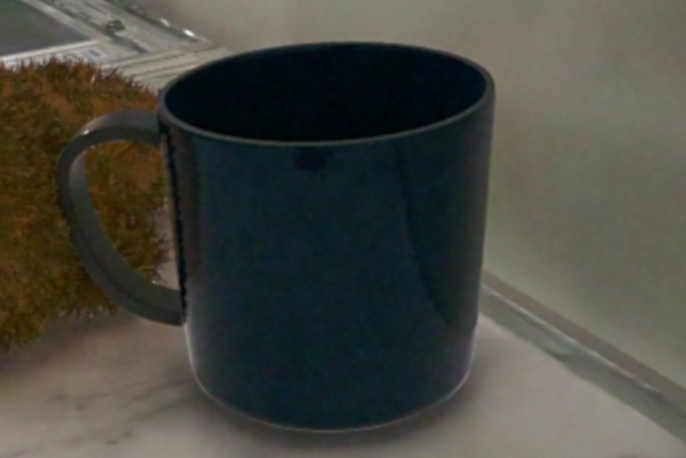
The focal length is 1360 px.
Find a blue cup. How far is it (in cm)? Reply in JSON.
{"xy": [281, 200], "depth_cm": 33.6}
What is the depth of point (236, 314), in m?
0.360
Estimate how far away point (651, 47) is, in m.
0.430
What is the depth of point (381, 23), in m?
0.574
